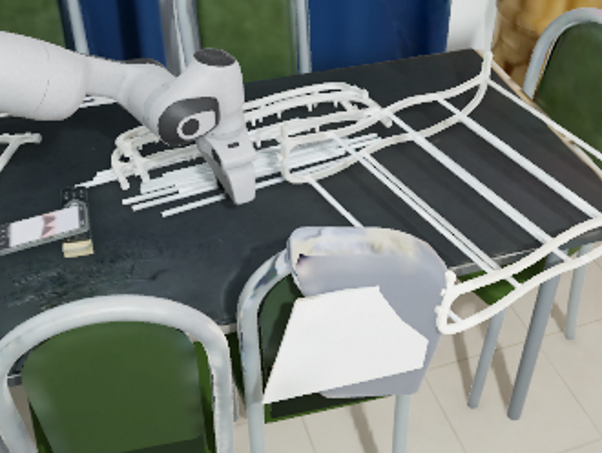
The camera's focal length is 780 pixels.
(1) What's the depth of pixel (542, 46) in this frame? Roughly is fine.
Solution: 1.8 metres.
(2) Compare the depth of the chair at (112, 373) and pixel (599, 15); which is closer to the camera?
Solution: The chair at (112, 373).
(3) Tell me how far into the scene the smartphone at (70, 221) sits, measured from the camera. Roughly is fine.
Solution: 1.4 metres.
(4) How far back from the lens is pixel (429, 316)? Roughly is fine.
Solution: 1.2 metres.
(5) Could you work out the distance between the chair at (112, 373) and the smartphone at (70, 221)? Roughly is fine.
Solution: 0.4 metres.
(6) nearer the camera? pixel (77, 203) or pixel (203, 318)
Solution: Pixel (203, 318).
